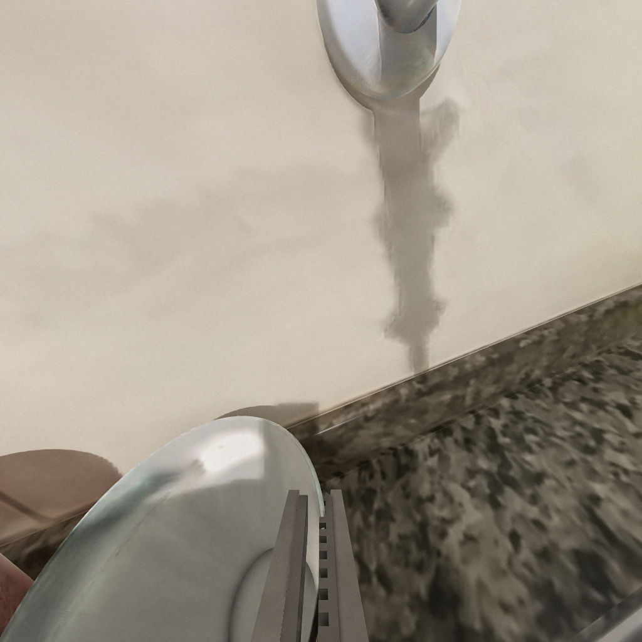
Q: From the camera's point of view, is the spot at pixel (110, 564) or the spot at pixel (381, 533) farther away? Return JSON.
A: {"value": "spot at pixel (381, 533)"}
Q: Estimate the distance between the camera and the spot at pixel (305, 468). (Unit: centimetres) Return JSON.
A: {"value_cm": 8}
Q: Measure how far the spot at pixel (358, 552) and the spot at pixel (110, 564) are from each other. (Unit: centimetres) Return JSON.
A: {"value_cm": 12}
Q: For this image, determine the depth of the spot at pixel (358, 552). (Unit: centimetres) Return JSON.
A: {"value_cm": 14}
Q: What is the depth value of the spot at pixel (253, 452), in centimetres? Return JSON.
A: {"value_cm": 11}
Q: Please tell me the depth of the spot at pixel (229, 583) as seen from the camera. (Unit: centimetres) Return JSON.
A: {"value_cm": 12}
